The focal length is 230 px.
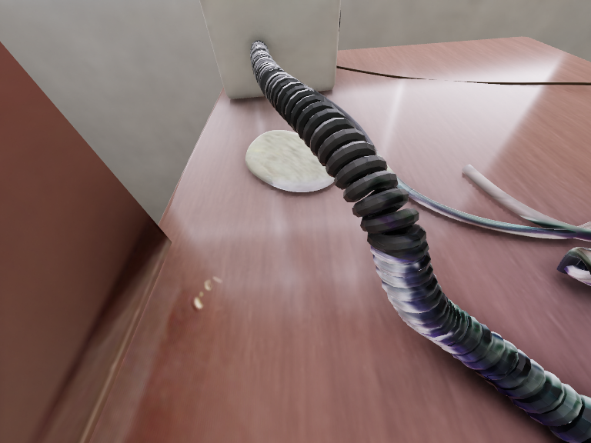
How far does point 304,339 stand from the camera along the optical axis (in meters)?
0.086

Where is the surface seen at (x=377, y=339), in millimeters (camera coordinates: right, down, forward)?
(30, 44, 85)

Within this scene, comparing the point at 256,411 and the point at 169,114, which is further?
the point at 169,114

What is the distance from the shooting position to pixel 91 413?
73 millimetres

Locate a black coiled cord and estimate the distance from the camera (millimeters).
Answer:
(426, 301), 59 millimeters

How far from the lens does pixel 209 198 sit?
13.9 cm

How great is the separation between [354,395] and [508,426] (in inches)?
1.75

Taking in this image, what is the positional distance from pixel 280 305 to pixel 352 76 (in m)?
0.252

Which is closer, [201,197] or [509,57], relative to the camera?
[201,197]

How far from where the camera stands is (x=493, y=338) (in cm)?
7.0

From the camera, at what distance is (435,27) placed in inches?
18.37

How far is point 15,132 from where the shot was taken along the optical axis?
5.6 cm

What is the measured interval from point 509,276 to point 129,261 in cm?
15.6

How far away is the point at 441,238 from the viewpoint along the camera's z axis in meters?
0.111

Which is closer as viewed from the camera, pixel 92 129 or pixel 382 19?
pixel 382 19

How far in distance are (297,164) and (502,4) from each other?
63.5 centimetres

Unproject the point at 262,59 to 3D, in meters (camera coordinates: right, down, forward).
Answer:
(-0.017, -0.086, 0.122)

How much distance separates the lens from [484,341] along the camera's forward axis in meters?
0.068
